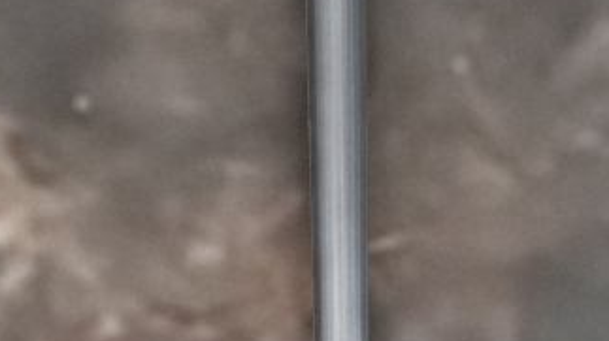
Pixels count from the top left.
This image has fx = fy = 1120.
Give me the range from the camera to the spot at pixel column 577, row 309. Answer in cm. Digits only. 12.8
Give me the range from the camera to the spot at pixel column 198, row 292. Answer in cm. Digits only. 12.7
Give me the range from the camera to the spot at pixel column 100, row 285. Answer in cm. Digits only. 12.7
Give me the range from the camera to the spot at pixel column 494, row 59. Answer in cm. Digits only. 11.7
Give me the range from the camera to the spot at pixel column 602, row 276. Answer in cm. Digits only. 12.6
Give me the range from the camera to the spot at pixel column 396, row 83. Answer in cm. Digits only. 11.8
